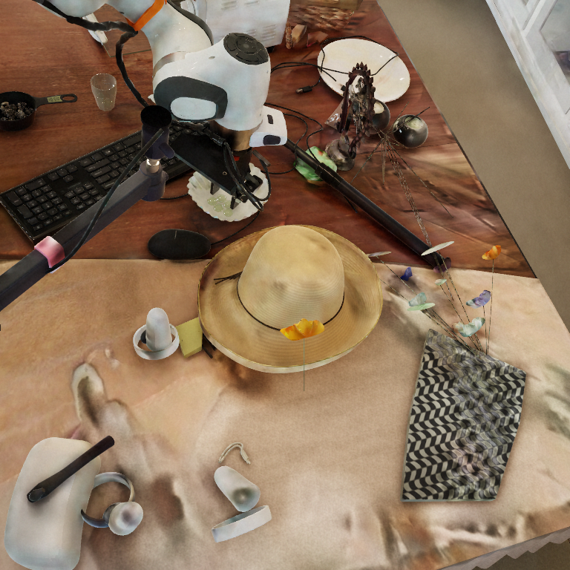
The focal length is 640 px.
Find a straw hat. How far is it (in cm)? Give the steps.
Location: (236, 315)
Edges: (198, 316), (379, 280)
Span in the image = sqrt((379 - 198)**2 + (316 - 280)**2) = 185 px
True span ~ 32.4 cm
Depth = focal length * true span / span in the image = 640 * 32.4 / 185 = 112.1 cm
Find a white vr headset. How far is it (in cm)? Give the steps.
Location: (67, 482)
Edges: (15, 485), (86, 507)
Span in the image = sqrt((86 - 15)**2 + (507 - 485)**2) = 74 px
True span ~ 10.1 cm
Depth = focal length * true span / span in the image = 640 * 10.1 / 74 = 87.4 cm
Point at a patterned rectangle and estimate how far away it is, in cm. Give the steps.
Location: (448, 444)
Edges: (409, 413), (514, 436)
Span in the image = sqrt((514 - 409)**2 + (436 - 413)**2) = 107 px
True span ~ 18.2 cm
Depth = focal length * true span / span in the image = 640 * 18.2 / 107 = 108.9 cm
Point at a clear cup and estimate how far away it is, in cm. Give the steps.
Location: (105, 101)
Edges: (103, 73), (103, 110)
Span in the image = 110 - 73 = 37 px
True span ~ 7.3 cm
Depth = focal length * true span / span in the image = 640 * 7.3 / 37 = 126.3 cm
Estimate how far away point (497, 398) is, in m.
1.091
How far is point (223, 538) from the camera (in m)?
0.848
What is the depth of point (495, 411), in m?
1.077
